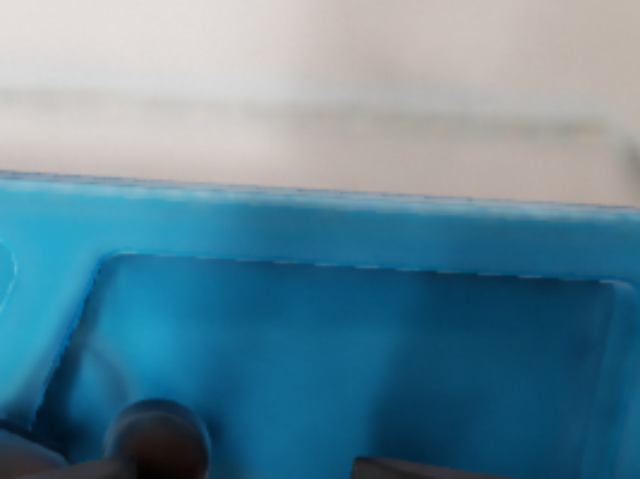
Please give distance of the spot at (413, 255) from the spot at (420, 439). Measure in mm. Answer: 20 mm
What's the camera depth reading for the spot at (99, 310), in mm? Answer: 72 mm
How far does the camera sit from the spot at (216, 465), in mm? Answer: 76 mm
I want to know how far the spot at (99, 310) is from the spot at (619, 350). Measure in mm. Answer: 49 mm
What's the range from the camera to the spot at (487, 429), in mm? Answer: 80 mm
I want to know how far the spot at (413, 255) is from the camera. Measure in mm. Answer: 71 mm
